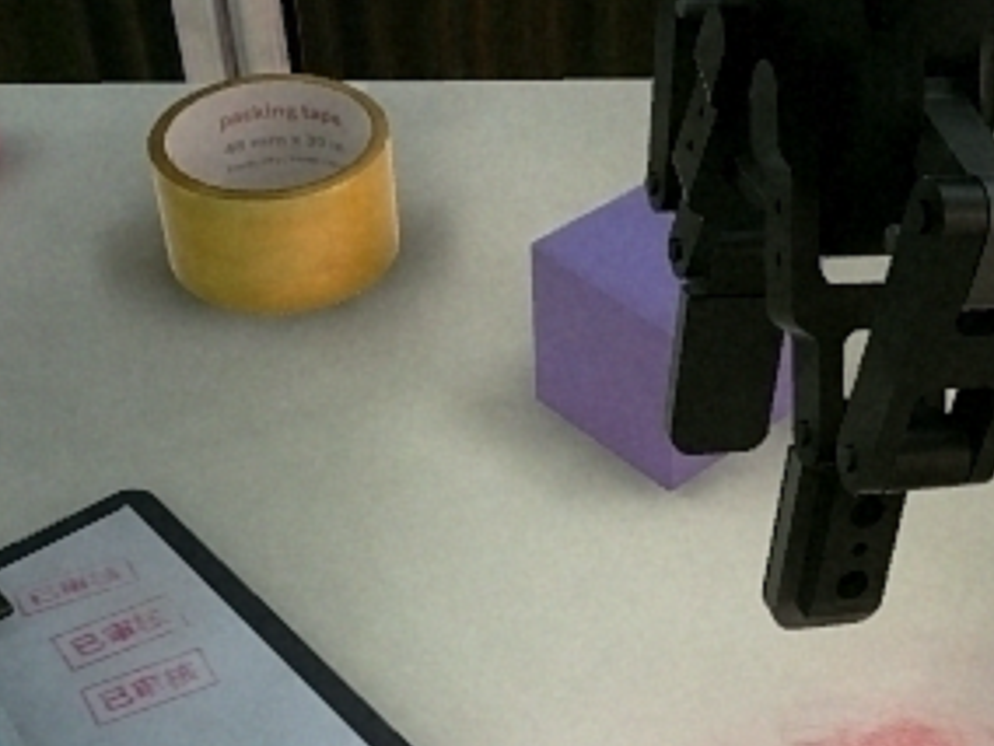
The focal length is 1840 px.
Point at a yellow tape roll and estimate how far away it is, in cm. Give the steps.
Location: (253, 225)
Opposite edges: (161, 209), (391, 176)
Size in the image = √((391 − 161)² + (209 − 176)²) = 232 px
True size ≈ 8.3 cm
Depth = focal length × true size ÷ size in the image = 1840 × 8.3 ÷ 232 = 65.8 cm
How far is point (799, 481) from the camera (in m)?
0.327
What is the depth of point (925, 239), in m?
0.271
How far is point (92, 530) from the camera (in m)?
0.583
